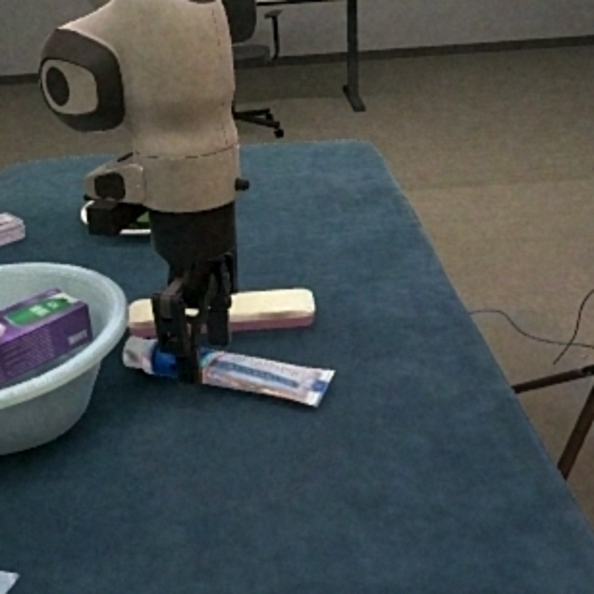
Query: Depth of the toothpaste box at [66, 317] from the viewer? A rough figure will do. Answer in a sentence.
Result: The camera sees the toothpaste box at [66, 317] at a depth of 70 centimeters.
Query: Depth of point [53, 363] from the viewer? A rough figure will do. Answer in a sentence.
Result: The camera sees point [53, 363] at a depth of 76 centimeters.
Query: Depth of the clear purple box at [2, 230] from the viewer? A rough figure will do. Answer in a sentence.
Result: The camera sees the clear purple box at [2, 230] at a depth of 103 centimeters.
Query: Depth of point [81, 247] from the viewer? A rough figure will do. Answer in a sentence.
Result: The camera sees point [81, 247] at a depth of 102 centimeters.
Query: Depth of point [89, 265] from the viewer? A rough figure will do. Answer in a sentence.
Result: The camera sees point [89, 265] at a depth of 97 centimeters.
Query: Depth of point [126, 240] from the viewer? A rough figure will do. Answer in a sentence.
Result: The camera sees point [126, 240] at a depth of 104 centimeters.
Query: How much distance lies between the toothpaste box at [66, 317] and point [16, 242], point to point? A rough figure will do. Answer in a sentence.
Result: Measured in 3D, the distance from the toothpaste box at [66, 317] to point [16, 242] is 41 centimeters.
